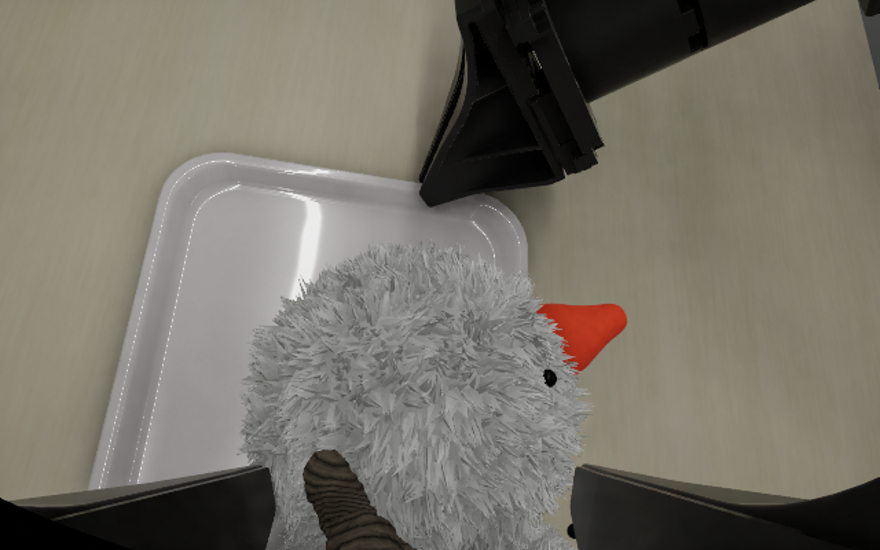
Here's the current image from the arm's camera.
1. I need to know which of the plush snowman and the surface at x=25, y=480 is closer to the gripper fingertips. Reply in plain English.
closer: the plush snowman
2. How far in front of the end effector tip, along its axis, is the surface at x=630, y=344? Reply in plain English.
22.1 cm forward.
3. How much reach is still needed along the approach axis to get level with the surface at x=51, y=443? Reply in plain English.
It's 12.8 cm.
4. Operator question: is the surface at x=51, y=443 on the right of the gripper? Reply YES or NO.
NO
5. How far left or right should I steer the arm to line up with the surface at x=630, y=344? Reply in plain English.
Looks like 11.2 cm to the right.
